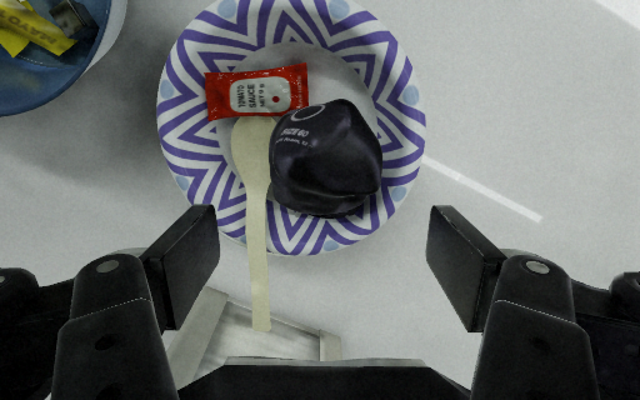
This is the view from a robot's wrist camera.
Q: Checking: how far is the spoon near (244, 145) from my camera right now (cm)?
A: 21.4
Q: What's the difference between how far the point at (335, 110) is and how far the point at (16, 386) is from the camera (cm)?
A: 9.8
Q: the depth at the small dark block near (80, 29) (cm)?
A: 20.5
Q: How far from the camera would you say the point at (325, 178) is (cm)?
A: 15.9
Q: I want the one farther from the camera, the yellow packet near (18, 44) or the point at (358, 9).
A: yellow packet near (18, 44)
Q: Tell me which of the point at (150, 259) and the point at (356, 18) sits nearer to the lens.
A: point at (150, 259)
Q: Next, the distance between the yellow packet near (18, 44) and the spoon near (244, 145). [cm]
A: 17.3
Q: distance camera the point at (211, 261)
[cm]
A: 10.6
